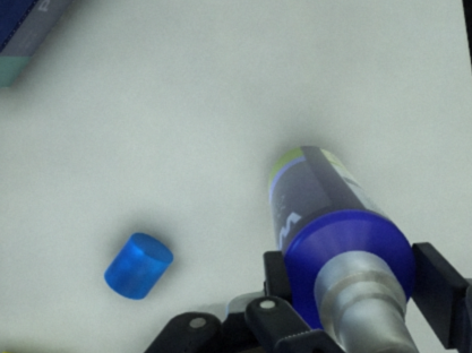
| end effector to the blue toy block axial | 11.2 centimetres |
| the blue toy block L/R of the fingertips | left |
